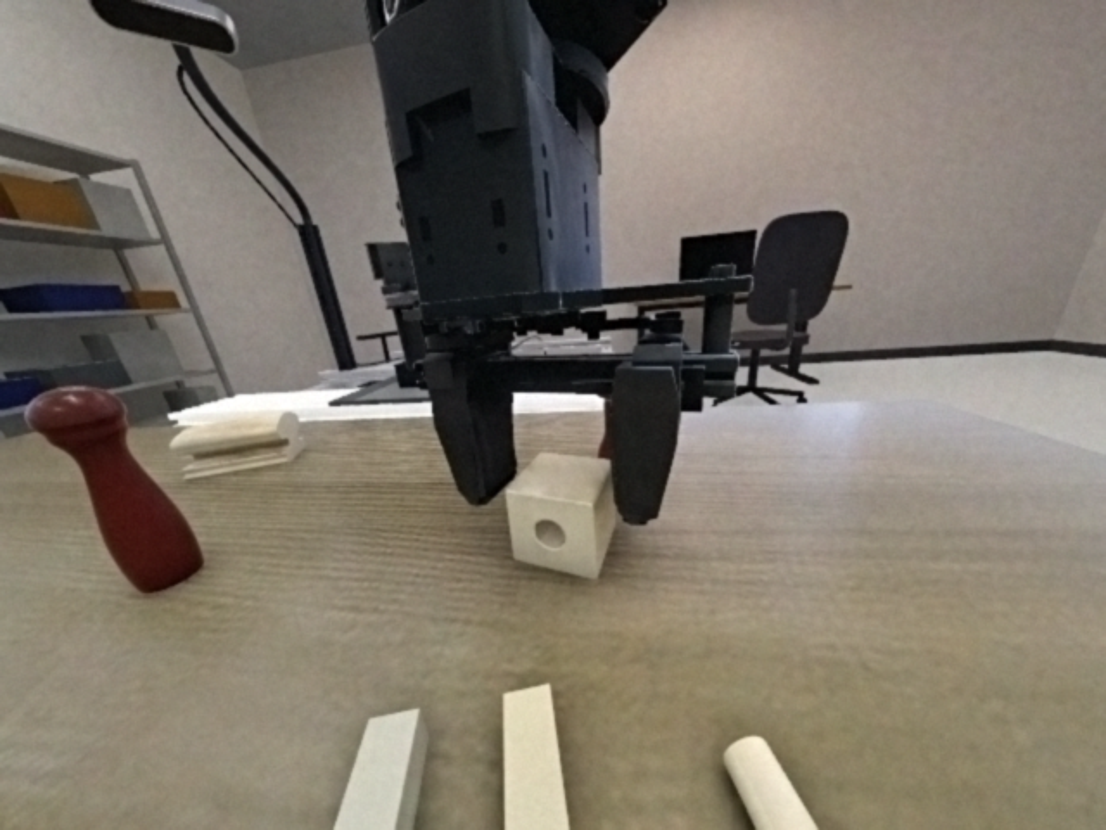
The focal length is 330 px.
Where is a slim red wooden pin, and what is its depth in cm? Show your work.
Pixel: (82, 426)
Edge pixels: (59, 387), (181, 581)
Size in the image = sqrt((181 - 59)**2 + (581 - 387)**2) = 229 px
True size ~ 7.2 cm
Distance = focal length * true size / size in the image = 330 * 7.2 / 229 = 10.4 cm
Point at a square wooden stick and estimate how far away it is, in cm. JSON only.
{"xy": [386, 784], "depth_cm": 5.7}
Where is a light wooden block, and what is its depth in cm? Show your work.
Pixel: (222, 446)
Edge pixels: (234, 420), (243, 471)
Size in the image = sqrt((243 - 234)**2 + (471 - 420)**2) = 52 px
True size ~ 3.2 cm
Distance = focal length * true size / size in the image = 330 * 3.2 / 52 = 20.3 cm
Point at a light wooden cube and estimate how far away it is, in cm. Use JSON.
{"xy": [572, 509], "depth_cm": 9.9}
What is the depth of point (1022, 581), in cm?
9.3
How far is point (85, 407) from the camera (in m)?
0.10
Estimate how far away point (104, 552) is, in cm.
14.1
